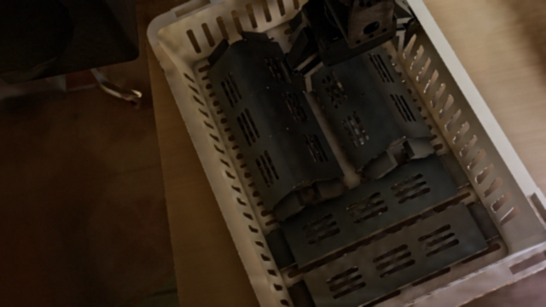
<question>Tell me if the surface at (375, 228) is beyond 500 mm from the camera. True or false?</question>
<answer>True</answer>
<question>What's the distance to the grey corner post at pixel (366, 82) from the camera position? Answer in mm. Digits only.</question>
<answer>701</answer>
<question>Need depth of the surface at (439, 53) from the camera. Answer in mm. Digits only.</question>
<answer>672</answer>
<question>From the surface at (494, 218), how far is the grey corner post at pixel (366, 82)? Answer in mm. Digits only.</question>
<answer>195</answer>
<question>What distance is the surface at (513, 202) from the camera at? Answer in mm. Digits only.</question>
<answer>636</answer>
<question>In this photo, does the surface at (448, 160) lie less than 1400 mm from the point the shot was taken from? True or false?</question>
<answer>True</answer>
